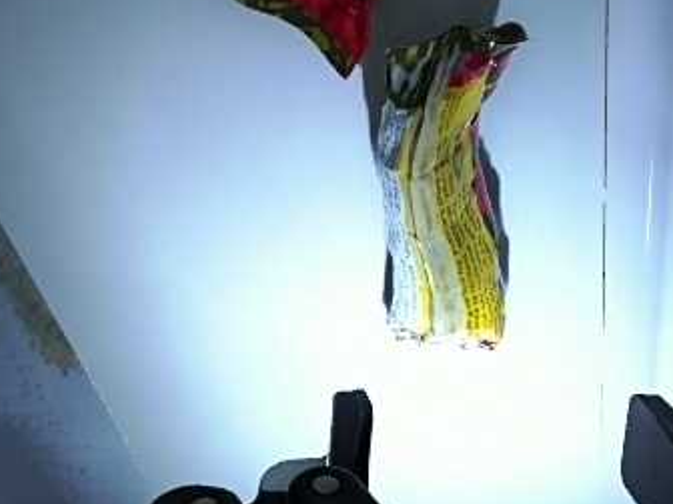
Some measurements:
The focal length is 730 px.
| the spot at (x=35, y=269) observed depth (inches) | 15 |
| the spot at (x=655, y=355) depth estimate (inches) | 13 |
| the spot at (x=143, y=307) depth from viewpoint (inches) | 15 |
